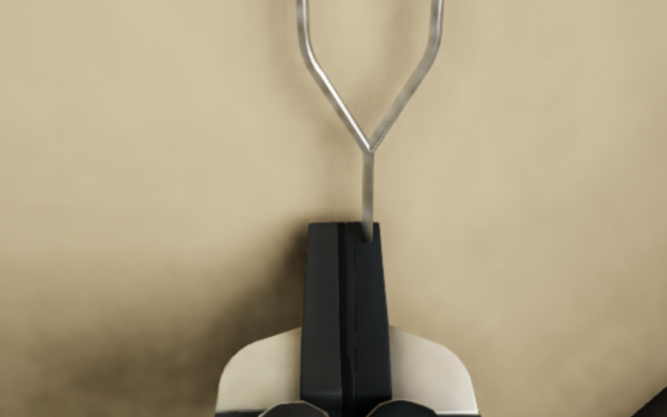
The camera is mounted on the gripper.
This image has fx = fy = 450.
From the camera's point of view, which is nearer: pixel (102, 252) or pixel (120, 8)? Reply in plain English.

I'd say pixel (120, 8).

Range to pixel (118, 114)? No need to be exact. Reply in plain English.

I'd estimate 0.08 m.

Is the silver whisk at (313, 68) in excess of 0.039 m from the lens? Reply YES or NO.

YES.

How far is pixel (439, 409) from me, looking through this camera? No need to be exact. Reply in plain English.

Pixel (439, 409) sits about 0.06 m away.

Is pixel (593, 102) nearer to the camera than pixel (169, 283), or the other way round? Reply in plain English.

Pixel (593, 102), by the look of it.

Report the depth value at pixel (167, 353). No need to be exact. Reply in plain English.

Close to 0.12 m.

